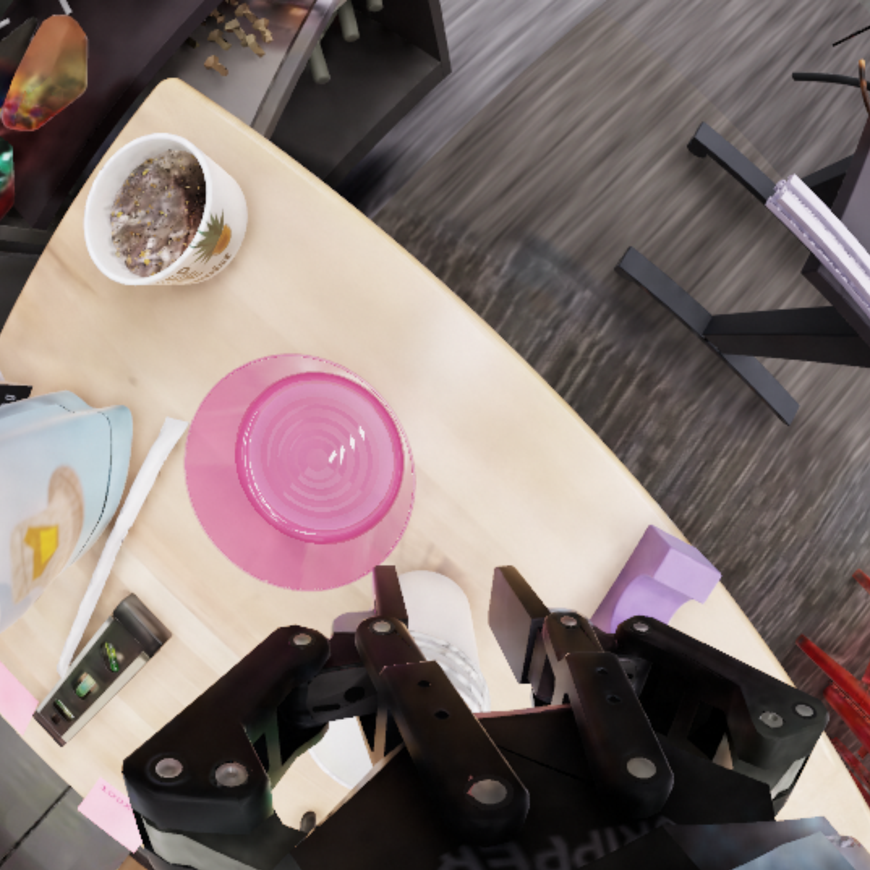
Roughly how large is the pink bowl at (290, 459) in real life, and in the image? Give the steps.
Actual span: about 12.3 cm
Edge pixels: (213, 387), (385, 558)
Span in the image = sqrt((385 - 213)^2 + (558 - 387)^2) = 243 px
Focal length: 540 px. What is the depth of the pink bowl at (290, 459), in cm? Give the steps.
Distance = focal length * actual span / span in the image = 540 * 12.3 / 243 = 27.3 cm
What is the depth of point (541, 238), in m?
1.148
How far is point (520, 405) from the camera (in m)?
0.273
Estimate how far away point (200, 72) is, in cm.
66.5
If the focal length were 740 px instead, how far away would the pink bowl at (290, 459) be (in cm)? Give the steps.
Distance = focal length * actual span / span in the image = 740 * 12.3 / 243 = 37.5 cm
